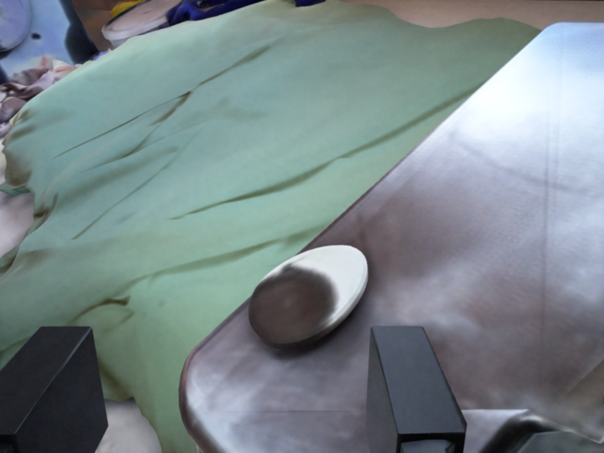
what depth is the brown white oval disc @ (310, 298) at About 137 millimeters.
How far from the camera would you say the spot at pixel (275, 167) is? About 347 millimeters.
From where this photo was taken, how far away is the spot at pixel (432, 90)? About 385 millimeters.
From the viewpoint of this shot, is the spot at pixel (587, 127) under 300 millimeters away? Yes.
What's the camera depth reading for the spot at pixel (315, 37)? About 536 millimeters.
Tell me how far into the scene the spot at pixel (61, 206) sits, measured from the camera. About 408 millimeters.
